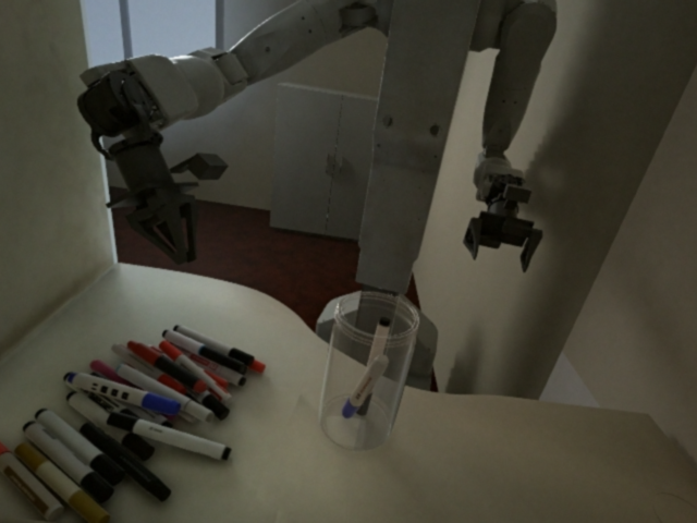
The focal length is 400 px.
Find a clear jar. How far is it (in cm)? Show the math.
Pixel: (367, 388)
Edge pixels: (354, 452), (380, 293)
Size in pixels = √((380 − 354)² + (452 − 293)²) = 161 px
True size ≈ 19.1 cm
Depth = focal length × true size ÷ size in pixels = 400 × 19.1 ÷ 161 = 47.5 cm
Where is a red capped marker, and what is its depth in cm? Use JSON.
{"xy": [41, 500], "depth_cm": 37.0}
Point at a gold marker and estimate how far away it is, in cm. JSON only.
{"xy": [66, 485], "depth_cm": 38.5}
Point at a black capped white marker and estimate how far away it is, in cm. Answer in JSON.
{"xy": [225, 350], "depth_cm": 57.0}
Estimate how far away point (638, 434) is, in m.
0.585
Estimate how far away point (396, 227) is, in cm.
115.5
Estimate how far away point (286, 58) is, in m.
0.949
